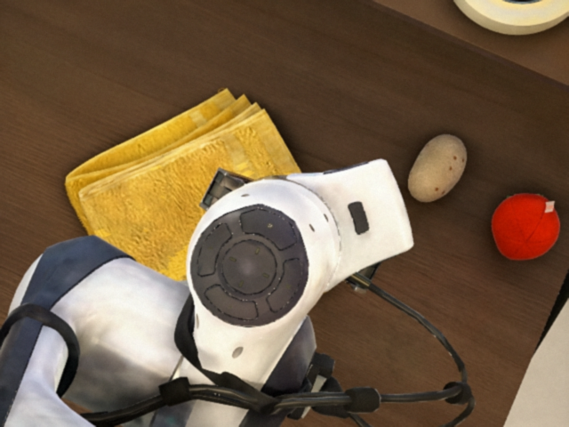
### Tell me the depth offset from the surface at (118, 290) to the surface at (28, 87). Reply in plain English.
The depth offset of the surface at (28, 87) relative to the surface at (118, 290) is 0.4 m.

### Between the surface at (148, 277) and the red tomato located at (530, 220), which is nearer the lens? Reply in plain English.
From the camera's viewpoint, the closer of the red tomato located at (530, 220) and the surface at (148, 277) is the surface at (148, 277).

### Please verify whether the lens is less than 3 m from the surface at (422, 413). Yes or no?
Yes

